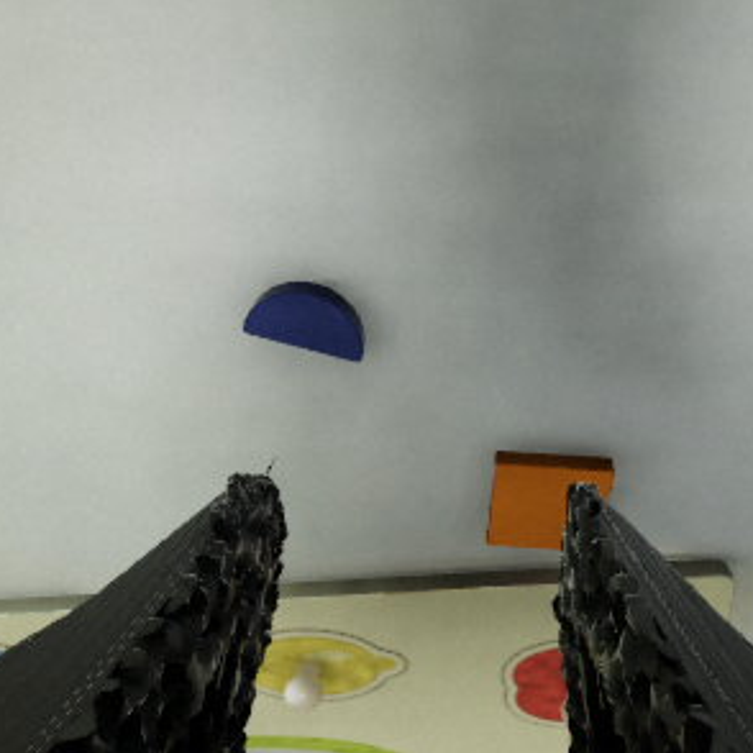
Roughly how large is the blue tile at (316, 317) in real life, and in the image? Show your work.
Actual size ≈ 2.1 cm
Edges: (256, 302), (363, 330)
Apparent size = √((363 − 256)² + (330 − 302)²) = 111 px
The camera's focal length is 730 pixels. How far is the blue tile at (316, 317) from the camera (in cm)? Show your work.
Depth = focal length × actual size / apparent size = 730 × 2.1 / 111 = 13.8 cm
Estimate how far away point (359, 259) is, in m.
0.137
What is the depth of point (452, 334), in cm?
14.5
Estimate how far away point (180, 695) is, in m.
0.067
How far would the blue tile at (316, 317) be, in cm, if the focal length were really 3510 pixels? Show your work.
Depth = focal length × actual size / apparent size = 3510 × 2.1 / 111 = 66.4 cm
